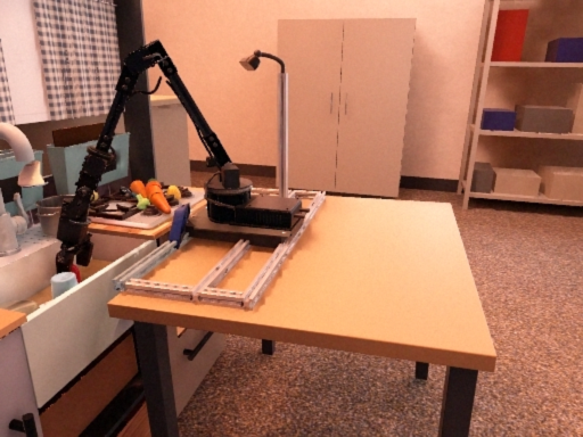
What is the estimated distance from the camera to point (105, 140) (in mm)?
791

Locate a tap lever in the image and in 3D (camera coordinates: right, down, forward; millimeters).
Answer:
[21,220], at (-510, 3, 811)

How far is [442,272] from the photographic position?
2.449 ft

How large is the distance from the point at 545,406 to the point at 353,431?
553mm

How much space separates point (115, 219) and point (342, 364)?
31.88 inches

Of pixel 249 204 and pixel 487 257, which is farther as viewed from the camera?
pixel 487 257

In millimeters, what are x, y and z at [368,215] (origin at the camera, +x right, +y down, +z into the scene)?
(186, -7, 1041)

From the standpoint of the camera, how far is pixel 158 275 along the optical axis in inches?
29.47

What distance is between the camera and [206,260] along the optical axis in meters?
0.809

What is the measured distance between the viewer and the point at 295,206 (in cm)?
87.3

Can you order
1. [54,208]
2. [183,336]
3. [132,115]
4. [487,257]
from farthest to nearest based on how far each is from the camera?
1. [487,257]
2. [132,115]
3. [183,336]
4. [54,208]

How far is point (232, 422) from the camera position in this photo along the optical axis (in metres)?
1.108

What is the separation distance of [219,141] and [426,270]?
464 mm

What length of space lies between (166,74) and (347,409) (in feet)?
3.098

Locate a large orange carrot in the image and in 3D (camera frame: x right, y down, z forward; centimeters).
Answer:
[150,188], at (-33.9, -7.3, 103.7)

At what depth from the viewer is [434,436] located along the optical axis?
1079mm

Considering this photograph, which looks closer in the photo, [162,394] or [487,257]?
[162,394]

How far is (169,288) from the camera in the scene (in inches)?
26.08

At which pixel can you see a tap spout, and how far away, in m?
[25, 180], 0.694 m

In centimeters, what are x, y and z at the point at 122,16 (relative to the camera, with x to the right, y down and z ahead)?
(-43.8, -52.4, 111.5)
